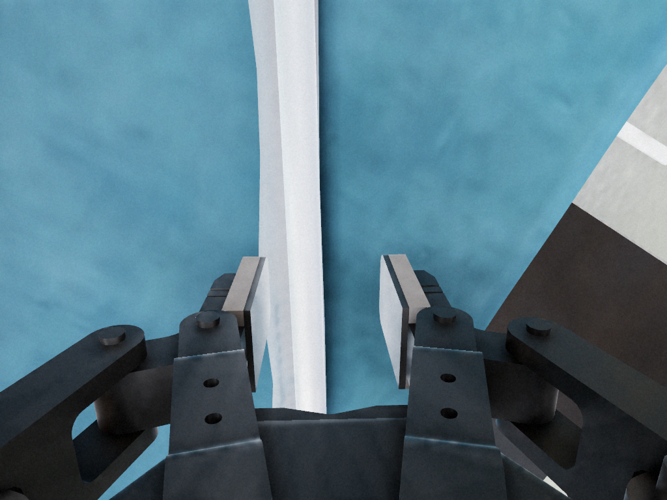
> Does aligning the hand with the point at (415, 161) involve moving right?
Yep.
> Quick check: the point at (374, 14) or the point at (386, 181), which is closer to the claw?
The point at (386, 181).
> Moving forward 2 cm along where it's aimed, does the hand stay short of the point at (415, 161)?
Yep.
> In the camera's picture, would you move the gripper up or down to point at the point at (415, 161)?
Up.
